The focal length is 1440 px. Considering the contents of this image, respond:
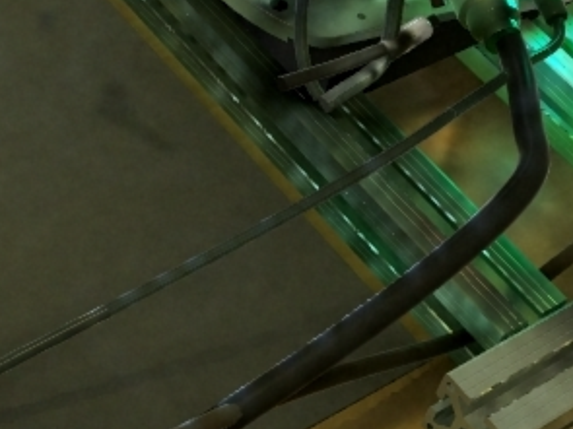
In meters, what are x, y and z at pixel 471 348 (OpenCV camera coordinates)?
(0.075, 0.054, 0.587)

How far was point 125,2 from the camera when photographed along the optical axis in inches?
27.77

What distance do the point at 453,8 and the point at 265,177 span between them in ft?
0.36

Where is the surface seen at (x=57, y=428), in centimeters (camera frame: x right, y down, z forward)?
(-8.6, 8.0, 53.8)

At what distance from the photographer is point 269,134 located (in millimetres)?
647

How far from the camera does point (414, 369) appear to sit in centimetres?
58.9

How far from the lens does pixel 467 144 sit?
2.243ft

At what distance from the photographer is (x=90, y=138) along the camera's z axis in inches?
25.14

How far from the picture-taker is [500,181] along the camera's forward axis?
2.203ft

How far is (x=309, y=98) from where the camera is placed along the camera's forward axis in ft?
2.08

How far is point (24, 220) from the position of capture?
1.972ft

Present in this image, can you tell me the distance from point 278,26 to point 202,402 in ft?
0.57

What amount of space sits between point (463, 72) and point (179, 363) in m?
0.24

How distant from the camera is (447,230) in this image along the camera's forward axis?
610mm

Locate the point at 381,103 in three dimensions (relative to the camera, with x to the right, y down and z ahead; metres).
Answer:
(0.045, -0.053, 0.692)

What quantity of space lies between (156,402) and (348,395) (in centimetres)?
7.7

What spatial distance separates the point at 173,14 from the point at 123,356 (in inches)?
7.25
